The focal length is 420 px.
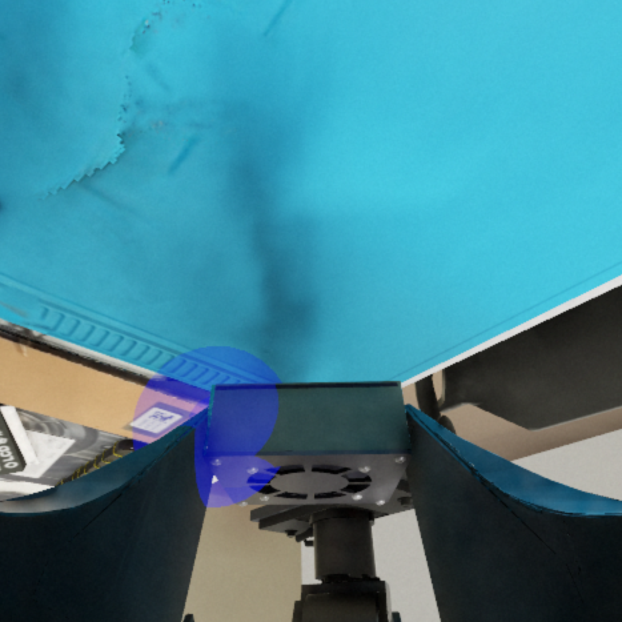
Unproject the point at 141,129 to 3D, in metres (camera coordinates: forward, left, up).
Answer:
(0.128, 0.051, 0.055)

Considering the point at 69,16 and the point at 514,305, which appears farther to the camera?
the point at 514,305

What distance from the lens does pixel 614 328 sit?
0.78 m

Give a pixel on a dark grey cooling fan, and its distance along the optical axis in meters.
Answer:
(320, 424), 0.130 meters

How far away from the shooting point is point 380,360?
234 mm

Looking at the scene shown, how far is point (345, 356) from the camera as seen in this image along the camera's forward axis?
0.753 feet

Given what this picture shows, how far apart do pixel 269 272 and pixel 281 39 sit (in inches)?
3.40

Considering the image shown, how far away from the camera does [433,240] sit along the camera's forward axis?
166mm

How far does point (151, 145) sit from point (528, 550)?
0.455 feet

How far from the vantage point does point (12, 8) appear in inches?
4.07

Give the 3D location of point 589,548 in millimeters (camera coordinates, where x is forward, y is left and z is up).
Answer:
(51, -33, -29)

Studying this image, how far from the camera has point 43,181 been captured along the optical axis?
0.14m

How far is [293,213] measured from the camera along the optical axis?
0.505ft

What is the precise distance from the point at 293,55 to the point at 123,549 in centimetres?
12.2

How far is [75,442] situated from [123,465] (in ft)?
0.89

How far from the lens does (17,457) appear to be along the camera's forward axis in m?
0.30

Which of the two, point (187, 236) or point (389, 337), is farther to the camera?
point (389, 337)

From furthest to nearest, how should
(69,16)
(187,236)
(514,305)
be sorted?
(514,305) → (187,236) → (69,16)
